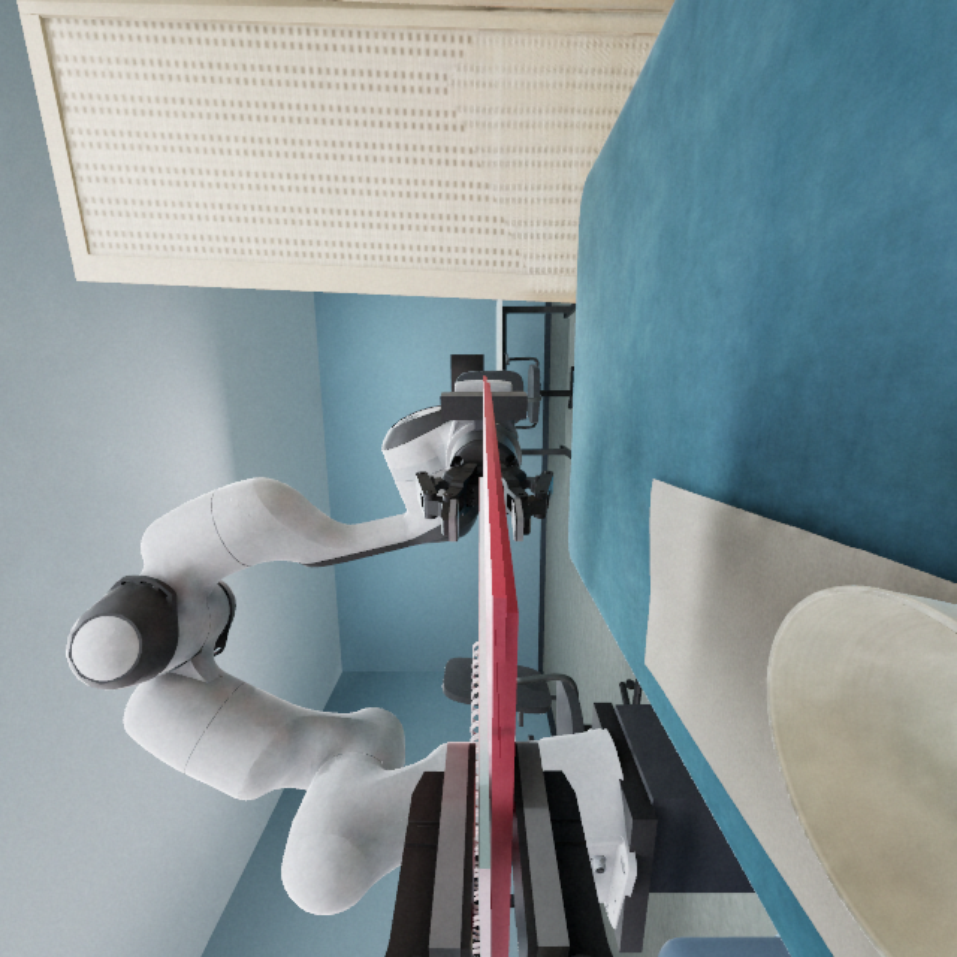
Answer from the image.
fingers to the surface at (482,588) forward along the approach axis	8.8 cm
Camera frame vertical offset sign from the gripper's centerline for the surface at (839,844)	Down
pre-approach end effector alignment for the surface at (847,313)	Right: 18.2 cm, up: 10.2 cm
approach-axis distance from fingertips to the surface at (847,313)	16.9 cm
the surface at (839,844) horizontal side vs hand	Right
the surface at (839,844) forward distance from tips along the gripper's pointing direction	3.8 cm
